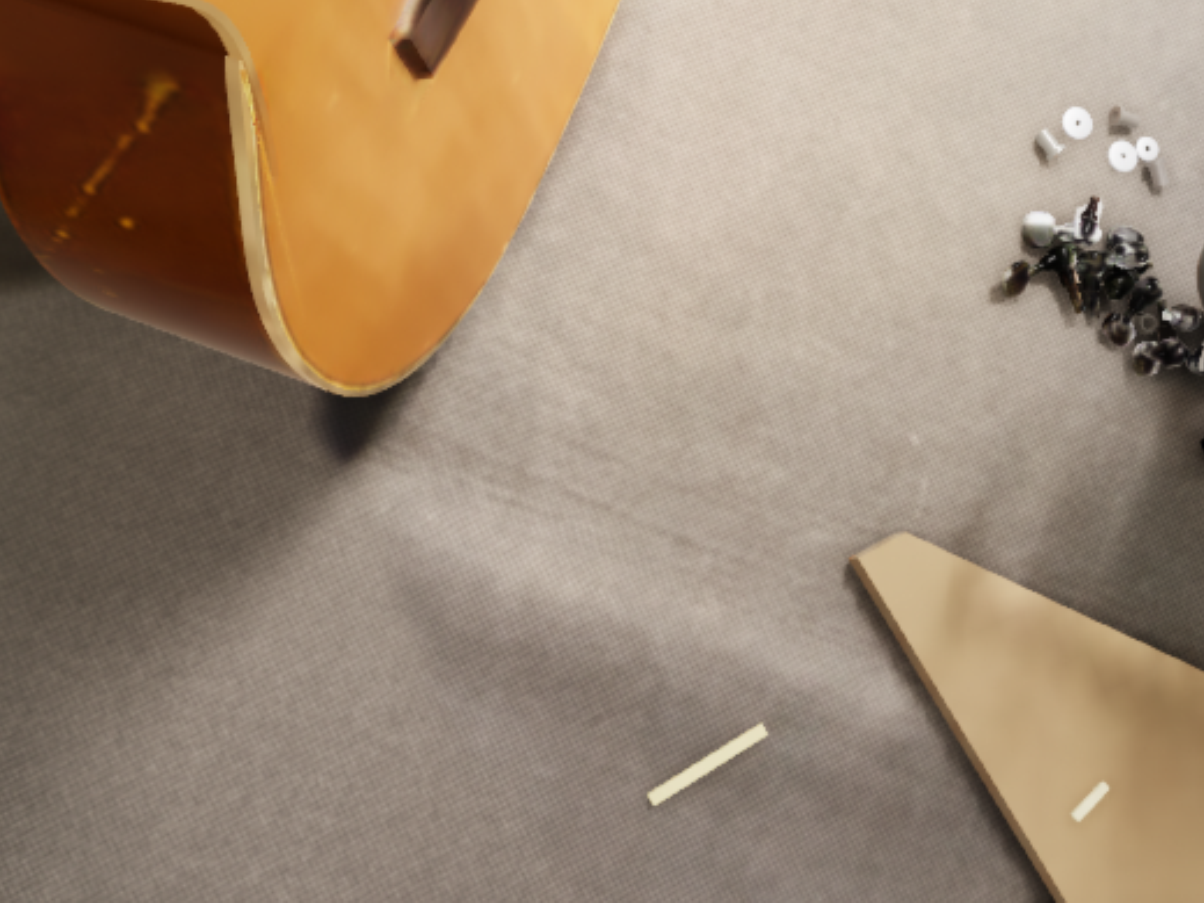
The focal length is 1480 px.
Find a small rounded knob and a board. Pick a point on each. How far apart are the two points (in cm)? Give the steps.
Small rounded knob: pixel (1038, 235), depth ~ 81.2 cm
Board: pixel (1170, 829), depth ~ 76.9 cm
Gap in the image plane ~ 31.7 cm
Depth gap = 81.2 - 76.9 = 4.3 cm
Total distance = sqrt(gap in the image plane**2 + depth gap**2) = sqrt(31.7**2 + 4.3**2) = 32.0 cm
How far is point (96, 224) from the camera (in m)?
0.485
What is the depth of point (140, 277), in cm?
50.3
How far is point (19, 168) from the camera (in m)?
0.479
